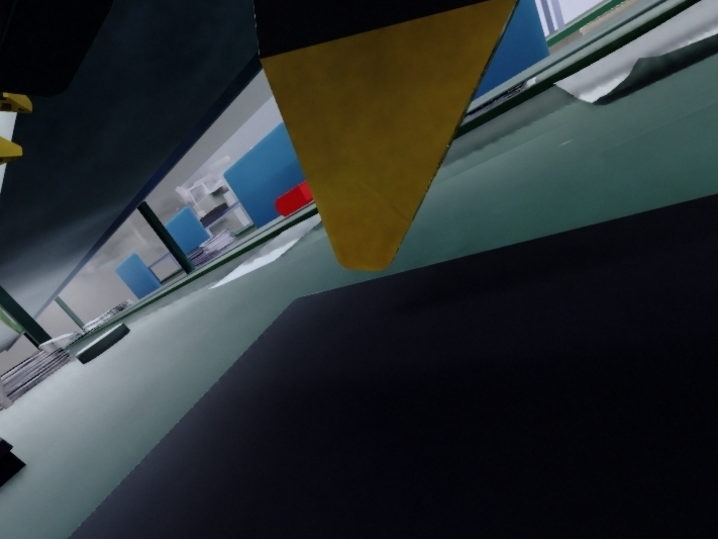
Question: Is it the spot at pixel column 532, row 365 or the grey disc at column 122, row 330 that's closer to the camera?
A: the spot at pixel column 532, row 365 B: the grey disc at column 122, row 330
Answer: A

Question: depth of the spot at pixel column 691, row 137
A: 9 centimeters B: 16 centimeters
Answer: B

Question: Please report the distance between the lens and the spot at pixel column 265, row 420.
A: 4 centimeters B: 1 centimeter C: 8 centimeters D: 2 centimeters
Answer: C

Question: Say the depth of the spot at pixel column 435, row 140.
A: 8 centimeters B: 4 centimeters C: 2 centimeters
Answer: A

